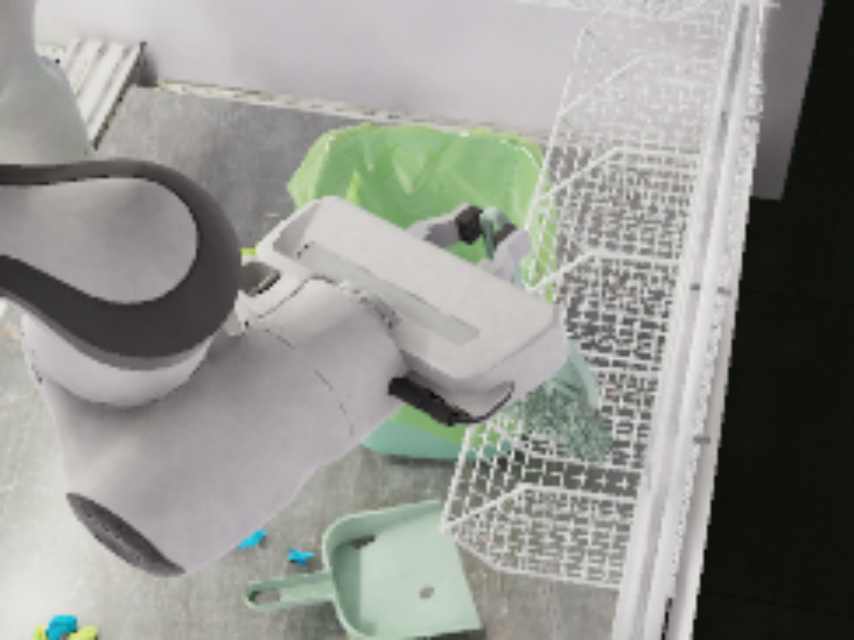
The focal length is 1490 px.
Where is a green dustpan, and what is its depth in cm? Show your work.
Position in the image: (411, 557)
Edges: (245, 604), (459, 563)
Apparent size = √((459 - 245)² + (604 - 563)²) = 218 px
Physical size ≈ 20.0 cm
Depth = focal length × physical size / apparent size = 1490 × 20.0 / 218 = 136.7 cm
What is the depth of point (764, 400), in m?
2.438
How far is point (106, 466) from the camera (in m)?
0.752
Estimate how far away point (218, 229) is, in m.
0.715
